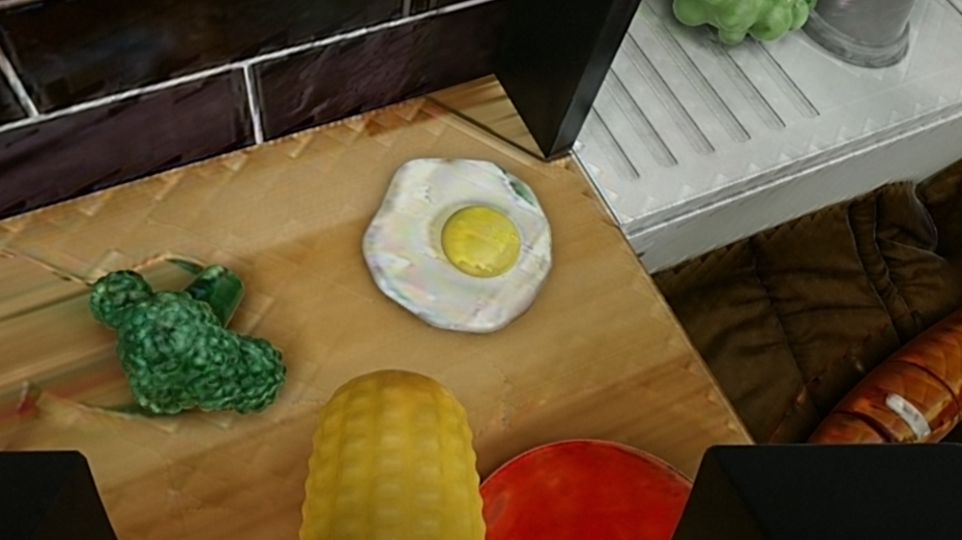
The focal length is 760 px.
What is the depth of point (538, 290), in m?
0.272
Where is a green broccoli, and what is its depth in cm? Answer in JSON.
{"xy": [204, 357], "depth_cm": 22.0}
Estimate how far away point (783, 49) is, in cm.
34.4
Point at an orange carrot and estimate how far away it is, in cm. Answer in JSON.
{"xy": [942, 380], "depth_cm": 35.7}
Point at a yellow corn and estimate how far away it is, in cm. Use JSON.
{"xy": [387, 431], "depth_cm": 14.1}
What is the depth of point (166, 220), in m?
0.278
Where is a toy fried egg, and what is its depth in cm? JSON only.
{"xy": [475, 279], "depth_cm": 26.9}
